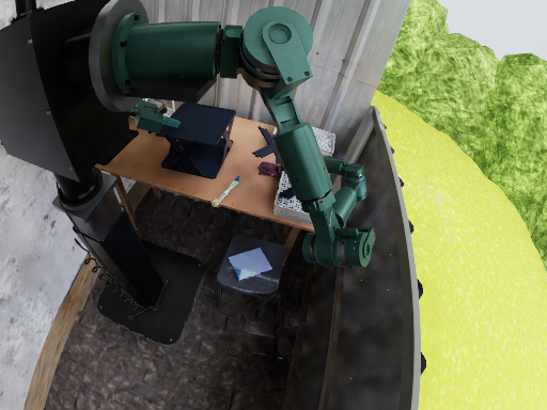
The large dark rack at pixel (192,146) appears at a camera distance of 83.2 cm.
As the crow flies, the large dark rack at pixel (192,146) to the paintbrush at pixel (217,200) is 21.4 cm.
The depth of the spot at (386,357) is 50.4 cm.
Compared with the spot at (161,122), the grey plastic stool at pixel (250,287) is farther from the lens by 36.4 cm.
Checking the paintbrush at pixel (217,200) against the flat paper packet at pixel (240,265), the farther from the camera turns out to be the flat paper packet.
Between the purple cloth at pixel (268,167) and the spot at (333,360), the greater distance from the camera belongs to the purple cloth at pixel (268,167).
